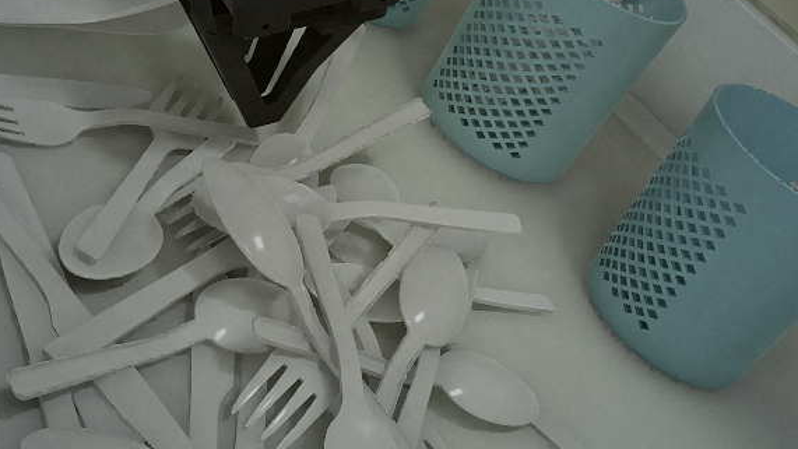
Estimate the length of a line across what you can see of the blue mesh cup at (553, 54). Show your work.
Real span ≈ 8.5 cm
Endpoints: (469, 6), (624, 95)
Span in the image = √((624 - 469)² + (95 - 6)²) = 179 px
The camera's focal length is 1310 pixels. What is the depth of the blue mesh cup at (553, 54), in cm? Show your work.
Distance = focal length · real span / span in the image = 1310 · 8.5 / 179 = 62.2 cm
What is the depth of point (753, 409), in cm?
59.1
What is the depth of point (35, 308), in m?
0.421
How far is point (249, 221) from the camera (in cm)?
44.2
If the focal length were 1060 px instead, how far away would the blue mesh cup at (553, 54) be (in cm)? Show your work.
Distance = focal length · real span / span in the image = 1060 · 8.5 / 179 = 50.3 cm
